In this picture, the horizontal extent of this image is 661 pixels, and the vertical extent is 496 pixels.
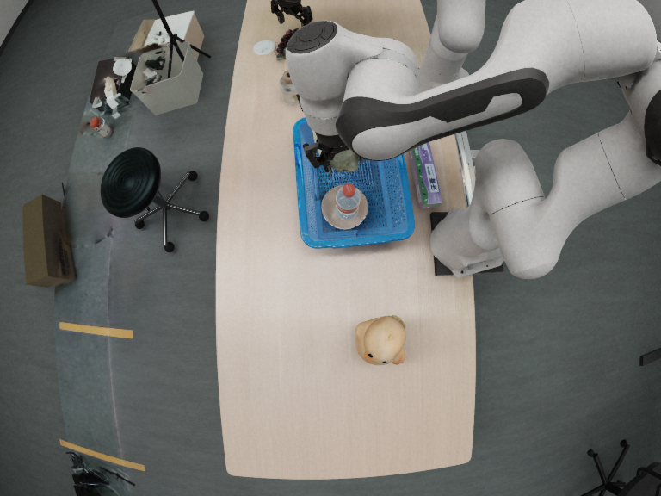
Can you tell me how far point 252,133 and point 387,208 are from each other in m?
0.46

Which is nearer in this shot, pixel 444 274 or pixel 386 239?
pixel 386 239

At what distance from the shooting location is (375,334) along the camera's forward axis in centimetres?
62.5

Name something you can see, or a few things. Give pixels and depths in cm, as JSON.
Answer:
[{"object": "plush duck", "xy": [377, 349], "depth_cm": 61.5}, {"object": "stool", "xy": [120, 195], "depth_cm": 119.0}, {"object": "bottle", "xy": [349, 213], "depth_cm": 78.5}]

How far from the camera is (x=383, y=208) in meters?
0.87

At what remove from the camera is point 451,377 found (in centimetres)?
79.5

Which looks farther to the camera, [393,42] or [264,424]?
[264,424]

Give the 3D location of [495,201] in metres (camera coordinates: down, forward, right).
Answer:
(-0.079, 0.500, 0.277)

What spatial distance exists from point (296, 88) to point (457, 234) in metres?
0.47

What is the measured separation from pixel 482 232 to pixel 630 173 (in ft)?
1.07

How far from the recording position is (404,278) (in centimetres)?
84.4

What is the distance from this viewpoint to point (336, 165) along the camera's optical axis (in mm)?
666

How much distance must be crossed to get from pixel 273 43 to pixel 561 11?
101.1cm

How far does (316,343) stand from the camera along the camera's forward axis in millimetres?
818

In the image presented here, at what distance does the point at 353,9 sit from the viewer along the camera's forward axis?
1.02 m

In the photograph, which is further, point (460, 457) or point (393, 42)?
point (460, 457)

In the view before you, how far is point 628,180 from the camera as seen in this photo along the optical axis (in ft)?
1.02

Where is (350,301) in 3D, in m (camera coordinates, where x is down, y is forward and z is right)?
(0.138, 0.835, 0.052)
